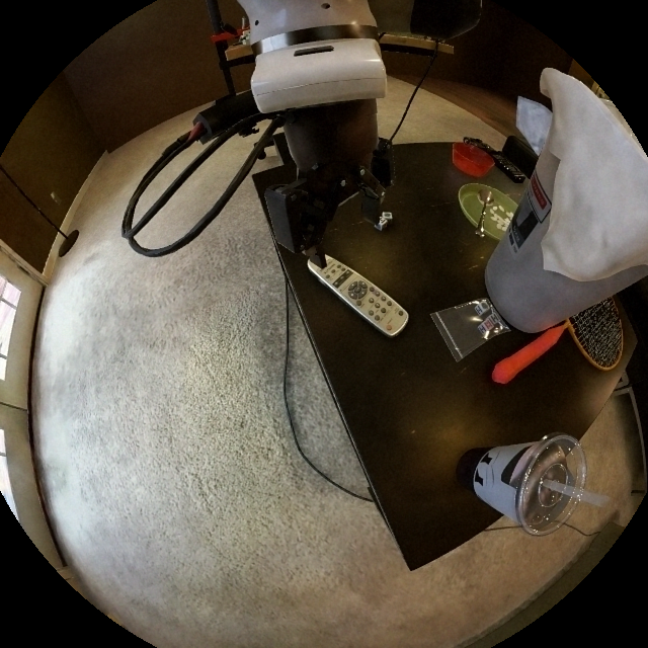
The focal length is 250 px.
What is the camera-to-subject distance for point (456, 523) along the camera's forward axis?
0.729ft

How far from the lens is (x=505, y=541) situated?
0.441 m

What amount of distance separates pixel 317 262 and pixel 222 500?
72.3 cm

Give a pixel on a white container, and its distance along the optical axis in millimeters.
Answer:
(584, 234), 122 millimeters

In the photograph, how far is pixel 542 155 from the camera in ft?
0.521

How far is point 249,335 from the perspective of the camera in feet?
2.536

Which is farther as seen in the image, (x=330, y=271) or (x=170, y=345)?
(x=170, y=345)

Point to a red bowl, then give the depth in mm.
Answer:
(468, 163), 450 mm

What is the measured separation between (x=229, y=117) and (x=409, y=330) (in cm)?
32.3

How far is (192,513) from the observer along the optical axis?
0.543 meters

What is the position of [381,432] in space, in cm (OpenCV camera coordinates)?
(7.0, 13.3, 28.3)

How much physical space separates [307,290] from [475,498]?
385 millimetres

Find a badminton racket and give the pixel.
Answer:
(547, 338)

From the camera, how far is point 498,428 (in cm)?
26.9

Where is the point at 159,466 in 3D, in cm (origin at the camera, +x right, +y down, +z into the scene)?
(-53.6, 46.4, 60.2)

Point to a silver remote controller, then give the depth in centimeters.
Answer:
(378, 308), 32.9 centimeters

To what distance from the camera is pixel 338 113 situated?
0.123 meters

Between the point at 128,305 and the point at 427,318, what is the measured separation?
112.3 cm

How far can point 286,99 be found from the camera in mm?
81

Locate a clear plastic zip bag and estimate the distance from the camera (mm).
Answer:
(484, 323), 311 mm

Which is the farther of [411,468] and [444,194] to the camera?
[444,194]

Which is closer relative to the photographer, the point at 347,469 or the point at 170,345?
the point at 347,469
